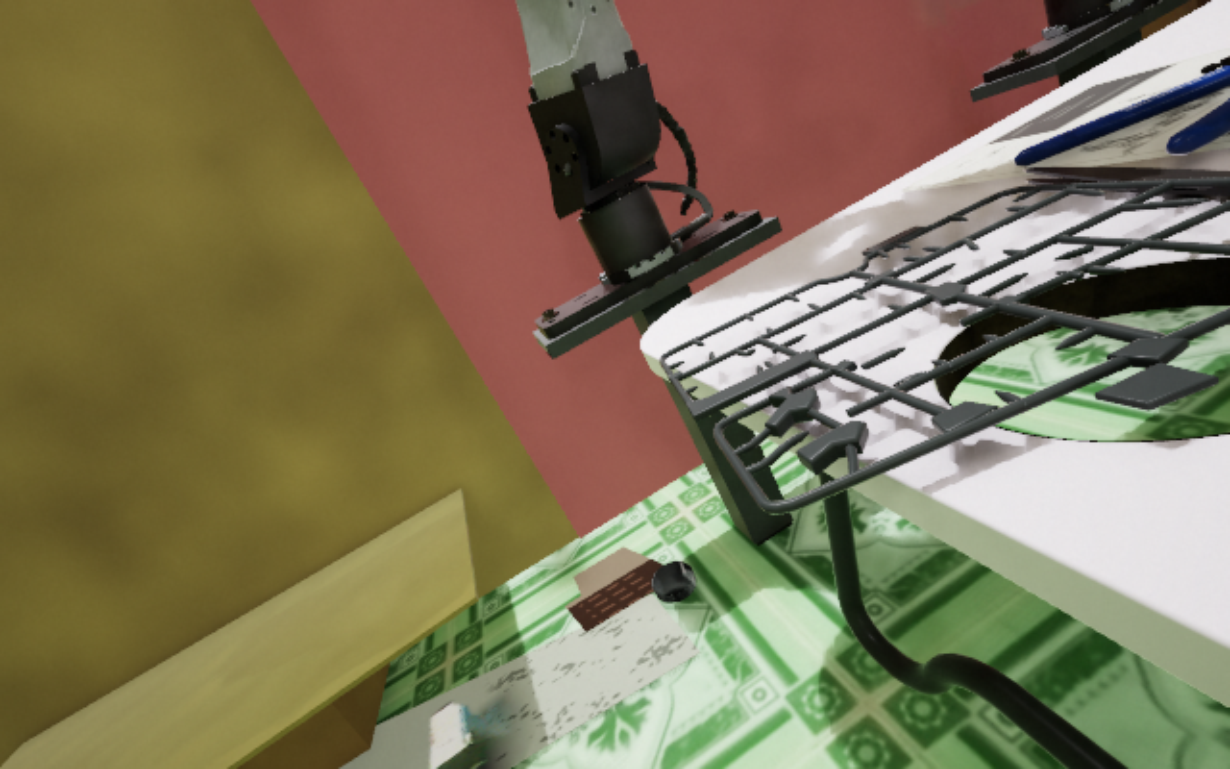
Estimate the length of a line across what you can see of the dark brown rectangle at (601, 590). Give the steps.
Physical size ~ 10.2 cm
Edges: (568, 611), (653, 559)
Apparent size = sqrt((653 - 568)**2 + (611 - 559)**2) = 100 px
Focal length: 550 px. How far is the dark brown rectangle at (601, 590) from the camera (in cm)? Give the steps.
Depth = focal length * physical size / apparent size = 550 * 10.2 / 100 = 56.1 cm
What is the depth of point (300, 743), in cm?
50.4
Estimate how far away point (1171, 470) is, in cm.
9.2
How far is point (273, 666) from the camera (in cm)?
45.7
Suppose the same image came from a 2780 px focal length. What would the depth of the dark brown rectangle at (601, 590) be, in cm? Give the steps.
Depth = focal length * physical size / apparent size = 2780 * 10.2 / 100 = 283.6 cm
